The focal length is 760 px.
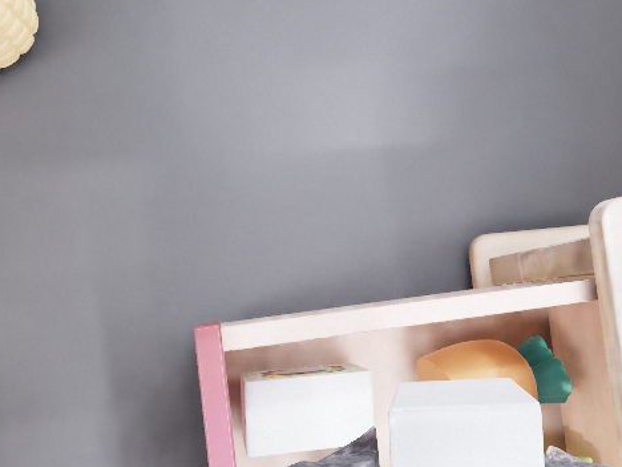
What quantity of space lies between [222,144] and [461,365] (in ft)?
0.377

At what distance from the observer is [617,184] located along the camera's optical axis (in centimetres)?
29.3

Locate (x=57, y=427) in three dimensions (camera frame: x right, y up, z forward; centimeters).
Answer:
(-7.8, -6.1, 26.3)

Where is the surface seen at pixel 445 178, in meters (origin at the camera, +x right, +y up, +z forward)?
(0.052, 0.021, 0.285)

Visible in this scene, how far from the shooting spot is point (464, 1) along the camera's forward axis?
0.960ft

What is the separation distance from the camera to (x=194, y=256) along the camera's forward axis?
0.272m

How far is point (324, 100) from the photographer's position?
282 millimetres

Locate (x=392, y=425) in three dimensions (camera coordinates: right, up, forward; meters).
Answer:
(0.011, -0.026, 0.103)

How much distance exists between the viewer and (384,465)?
25.6 centimetres

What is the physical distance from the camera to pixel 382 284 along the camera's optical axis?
278 millimetres

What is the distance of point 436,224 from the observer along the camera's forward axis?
28.3 centimetres

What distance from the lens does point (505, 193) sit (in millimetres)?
287

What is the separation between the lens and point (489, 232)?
285mm
